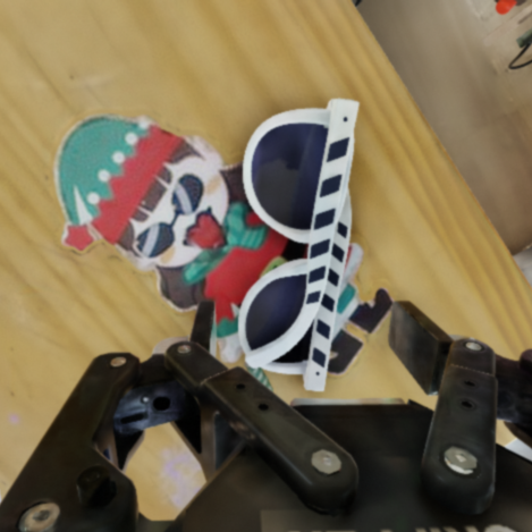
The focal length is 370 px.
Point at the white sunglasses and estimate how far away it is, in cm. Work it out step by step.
Pixel: (300, 211)
Endpoints: (286, 373), (302, 108)
Apparent size = sqrt((302 - 286)^2 + (373 - 108)^2) = 265 px
Real size ≈ 11.5 cm
Depth = focal length * real size / apparent size = 370 * 11.5 / 265 = 16.1 cm
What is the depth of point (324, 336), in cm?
16.9
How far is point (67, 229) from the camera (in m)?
0.17
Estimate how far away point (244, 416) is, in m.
0.08
